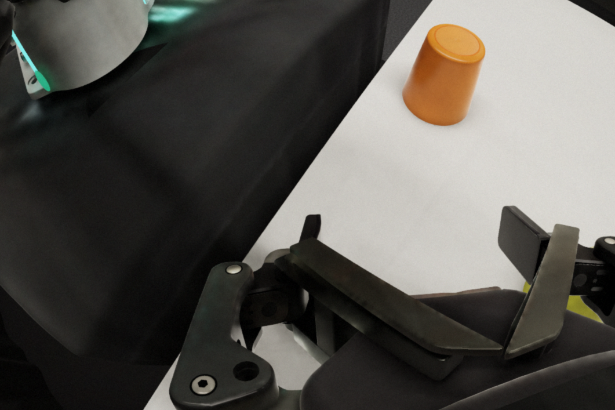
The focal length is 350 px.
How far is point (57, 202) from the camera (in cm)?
22.3
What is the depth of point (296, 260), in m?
0.100
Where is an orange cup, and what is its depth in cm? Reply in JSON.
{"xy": [445, 79], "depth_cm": 31.2}
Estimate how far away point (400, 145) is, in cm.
34.1
